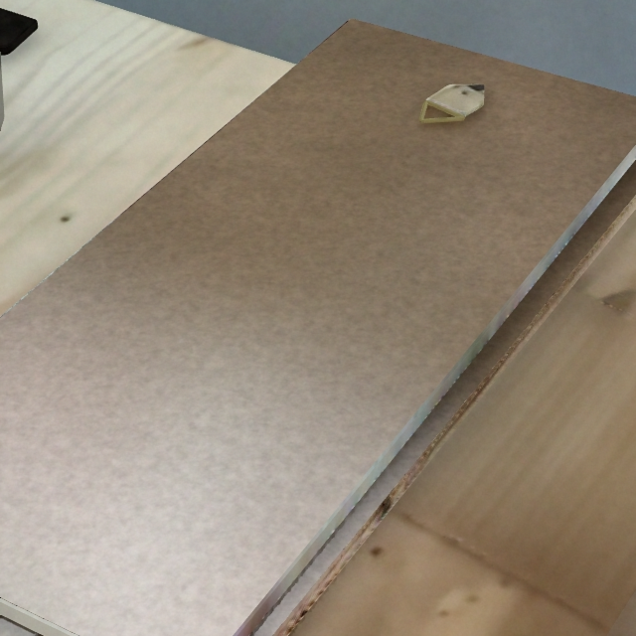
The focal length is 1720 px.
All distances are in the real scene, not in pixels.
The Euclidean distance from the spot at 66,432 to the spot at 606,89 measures 24.5 centimetres.
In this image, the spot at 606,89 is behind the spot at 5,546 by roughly 16.8 centimetres.
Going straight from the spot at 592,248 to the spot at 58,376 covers 18.4 centimetres.
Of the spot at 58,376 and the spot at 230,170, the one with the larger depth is the spot at 230,170.
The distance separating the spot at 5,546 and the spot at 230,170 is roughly 17.8 centimetres.
